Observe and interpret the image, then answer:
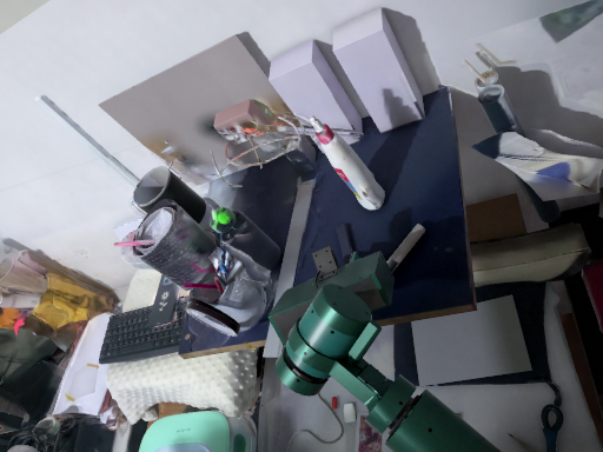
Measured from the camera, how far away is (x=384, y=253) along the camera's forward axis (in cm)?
76.4

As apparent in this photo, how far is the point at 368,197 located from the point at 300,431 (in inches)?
22.11

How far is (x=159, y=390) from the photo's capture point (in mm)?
1157

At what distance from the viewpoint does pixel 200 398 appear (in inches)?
42.93

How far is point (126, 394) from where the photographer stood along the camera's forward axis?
3.975ft

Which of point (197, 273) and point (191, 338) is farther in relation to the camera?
point (191, 338)

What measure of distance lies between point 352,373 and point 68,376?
46.80 inches

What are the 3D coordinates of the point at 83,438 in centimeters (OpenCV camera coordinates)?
(-53.5, 52.1, 120.3)

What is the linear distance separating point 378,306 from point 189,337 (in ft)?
1.42

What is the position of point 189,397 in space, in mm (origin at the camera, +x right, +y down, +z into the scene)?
(-257, 391, 1119)

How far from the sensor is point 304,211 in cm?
89.7

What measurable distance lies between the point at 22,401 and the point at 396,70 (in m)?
1.37

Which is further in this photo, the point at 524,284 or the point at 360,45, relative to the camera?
the point at 524,284

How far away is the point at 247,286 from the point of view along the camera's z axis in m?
0.76

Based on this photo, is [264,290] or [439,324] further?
[439,324]

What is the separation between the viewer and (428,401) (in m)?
0.41

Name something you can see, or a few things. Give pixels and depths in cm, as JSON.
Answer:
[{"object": "black flat rectangle", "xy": [530, 310], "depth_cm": 94.5}, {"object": "blank sheet", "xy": [498, 340], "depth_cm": 94.2}, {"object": "dark brown tape roll", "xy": [219, 318], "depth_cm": 72.1}, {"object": "white box", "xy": [311, 94], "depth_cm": 83.6}]

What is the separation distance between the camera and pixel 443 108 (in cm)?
86.2
